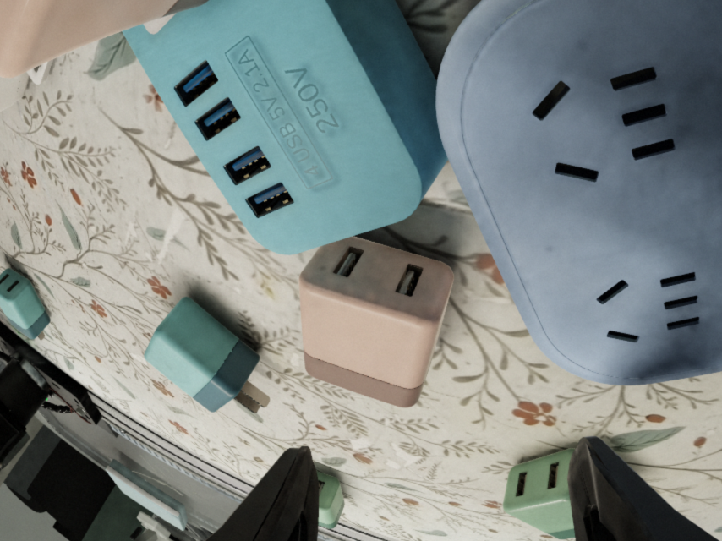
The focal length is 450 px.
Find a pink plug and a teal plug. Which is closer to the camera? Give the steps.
Pink plug: at (370, 346), depth ≈ 12.5 cm
Teal plug: at (190, 346), depth ≈ 17.1 cm
Compare the depths: 12.5 < 17.1
Closer to the camera: pink plug
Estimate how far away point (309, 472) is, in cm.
9.6
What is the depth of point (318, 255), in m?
0.125
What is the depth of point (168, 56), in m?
0.079
